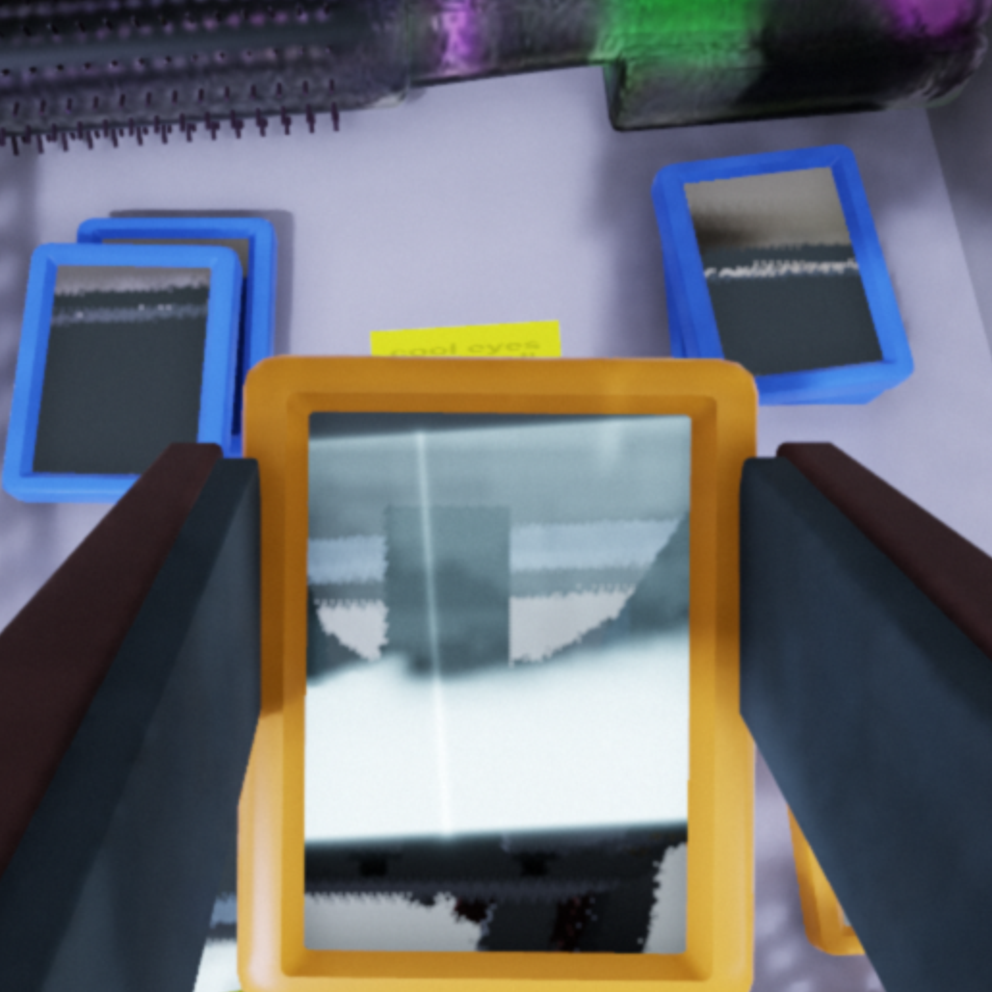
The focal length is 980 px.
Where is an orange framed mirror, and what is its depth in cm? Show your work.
Location: (470, 856)
Edge pixels: (262, 681), (739, 686)
Size in pixels = √((739 − 262)² + (686 − 681)²) = 477 px
Real size ≈ 3.8 cm
Depth = focal length × real size / size in pixels = 980 × 3.8 / 477 = 7.8 cm
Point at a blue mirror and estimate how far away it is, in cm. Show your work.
Location: (145, 347)
Edge pixels: (17, 366), (234, 382)
Size in pixels = √((234 − 17)² + (382 − 366)²) = 218 px
Real size ≈ 4.2 cm
Depth = focal length × real size / size in pixels = 980 × 4.2 / 218 = 18.9 cm
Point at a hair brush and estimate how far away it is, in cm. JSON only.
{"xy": [320, 26], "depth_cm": 19.5}
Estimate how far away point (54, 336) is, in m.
0.19
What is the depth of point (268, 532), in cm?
7.7
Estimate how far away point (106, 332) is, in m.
0.19
